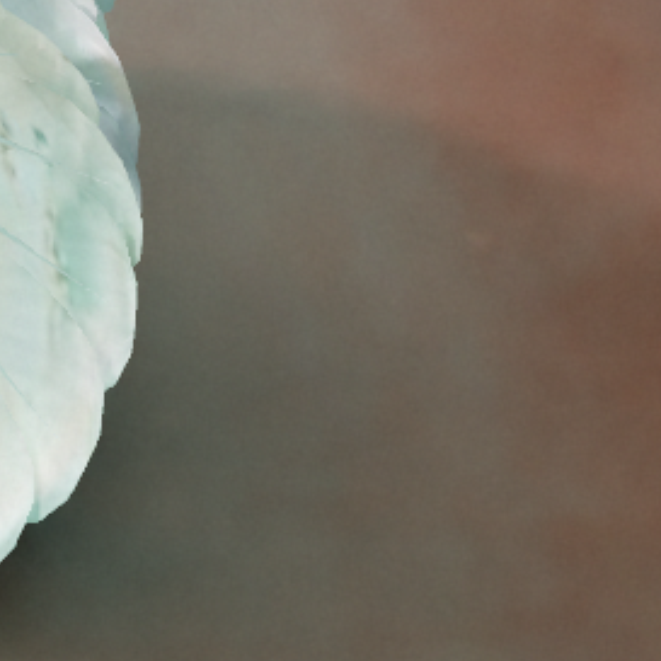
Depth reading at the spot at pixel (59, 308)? 0.480 meters
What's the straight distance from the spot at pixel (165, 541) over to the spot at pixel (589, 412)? 0.049 meters
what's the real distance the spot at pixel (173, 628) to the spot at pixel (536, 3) 0.134 meters
